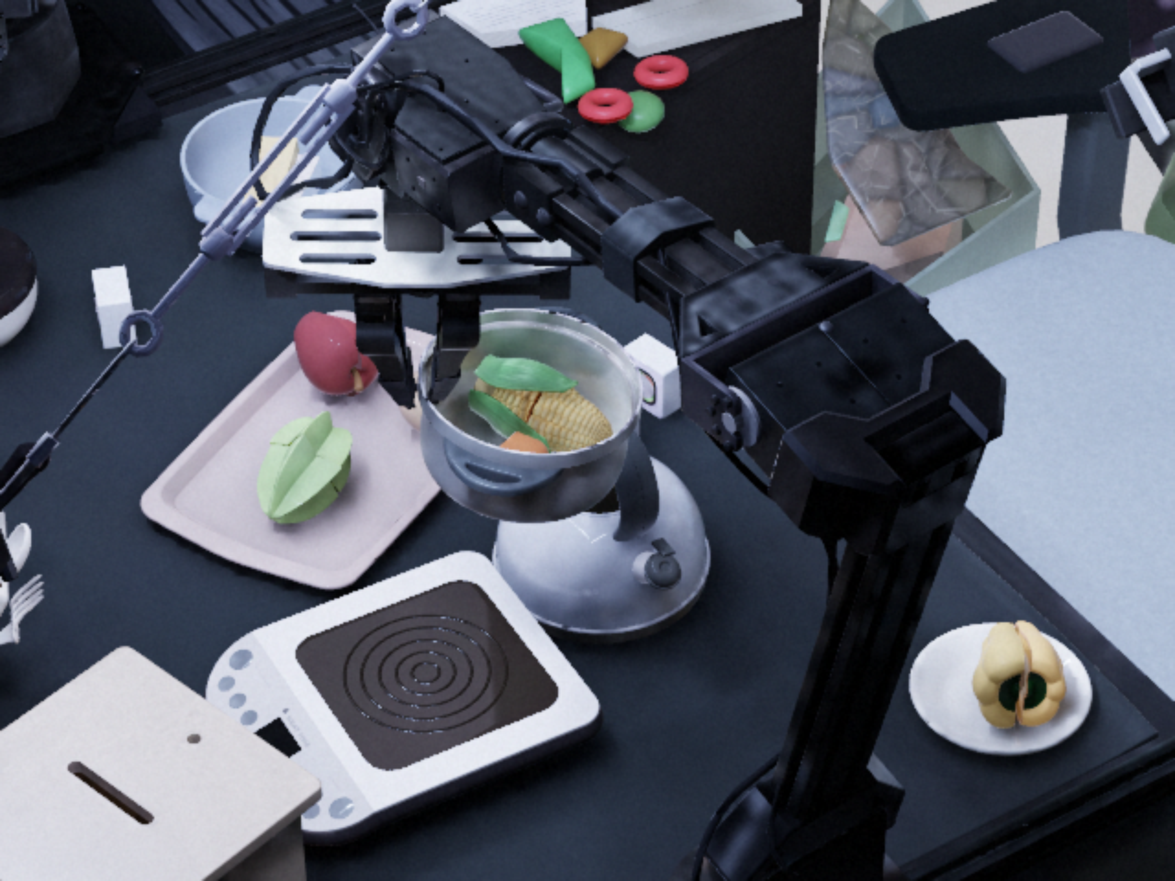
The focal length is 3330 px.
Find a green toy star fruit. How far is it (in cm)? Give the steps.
Position in the image: (303, 483)
Edges: (271, 437), (333, 499)
Size in the image = sqrt((333 - 271)^2 + (499 - 437)^2) = 88 px
Physical size ≈ 5.2 cm
Distance from the camera = focal length * physical size / size in the image = 3330 * 5.2 / 88 = 196.8 cm
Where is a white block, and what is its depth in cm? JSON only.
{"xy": [109, 318], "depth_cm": 204.9}
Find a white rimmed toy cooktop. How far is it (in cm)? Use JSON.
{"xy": [340, 696], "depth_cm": 179.3}
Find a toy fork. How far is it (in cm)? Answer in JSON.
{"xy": [11, 628], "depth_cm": 176.7}
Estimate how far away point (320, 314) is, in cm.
200.7
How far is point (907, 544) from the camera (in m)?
1.334
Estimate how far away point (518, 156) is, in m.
1.441
